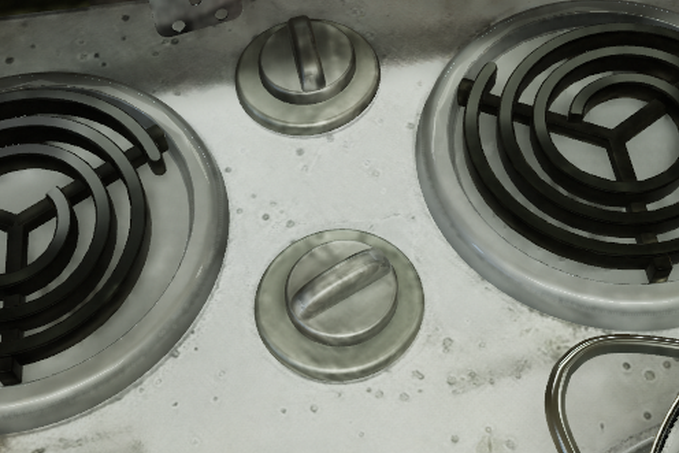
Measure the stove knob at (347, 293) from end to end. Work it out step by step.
True size ≈ 3.5 cm
Opposite edges: (284, 293), (398, 293)
Apparent size = 398 - 284 = 114 px
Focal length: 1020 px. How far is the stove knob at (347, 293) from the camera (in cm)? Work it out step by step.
Distance from the camera = focal length × true size / apparent size = 1020 × 3.5 / 114 = 31.3 cm
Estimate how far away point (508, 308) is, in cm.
32.6
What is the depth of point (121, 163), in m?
0.34
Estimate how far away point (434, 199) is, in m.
0.34
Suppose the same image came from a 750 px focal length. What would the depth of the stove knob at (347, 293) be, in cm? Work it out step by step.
Distance from the camera = focal length × true size / apparent size = 750 × 3.5 / 114 = 23.0 cm
